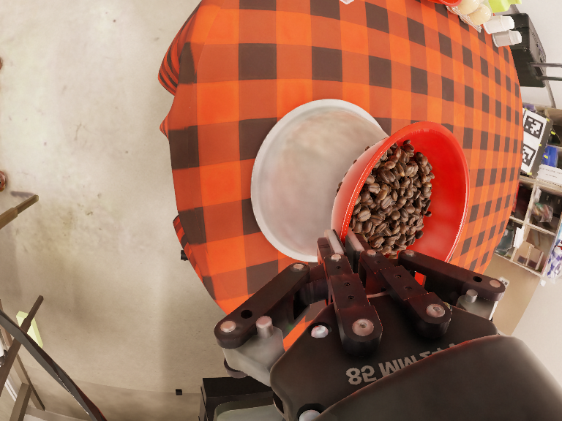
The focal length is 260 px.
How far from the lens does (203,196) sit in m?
0.248

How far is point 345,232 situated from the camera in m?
0.152

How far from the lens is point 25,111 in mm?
590

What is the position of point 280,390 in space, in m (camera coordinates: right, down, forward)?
(0.000, 0.051, 0.060)

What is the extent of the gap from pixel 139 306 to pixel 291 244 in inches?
41.72

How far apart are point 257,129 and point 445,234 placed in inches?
8.68

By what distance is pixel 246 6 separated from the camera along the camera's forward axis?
203mm

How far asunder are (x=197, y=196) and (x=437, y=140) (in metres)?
0.227

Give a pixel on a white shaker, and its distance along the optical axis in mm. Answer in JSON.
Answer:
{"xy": [489, 25], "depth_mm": 318}

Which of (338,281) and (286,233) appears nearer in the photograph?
(338,281)

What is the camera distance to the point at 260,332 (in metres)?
0.085

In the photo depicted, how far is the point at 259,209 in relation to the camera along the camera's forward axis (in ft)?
0.898

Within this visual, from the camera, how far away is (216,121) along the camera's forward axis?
232 millimetres

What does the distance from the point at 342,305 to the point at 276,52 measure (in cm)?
24.6

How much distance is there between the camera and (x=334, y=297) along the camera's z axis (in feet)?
0.299

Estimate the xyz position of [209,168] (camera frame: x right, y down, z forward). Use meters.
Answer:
(-0.070, -0.041, 0.243)

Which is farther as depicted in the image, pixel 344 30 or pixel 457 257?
pixel 457 257

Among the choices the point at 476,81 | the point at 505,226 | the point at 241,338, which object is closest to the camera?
the point at 241,338
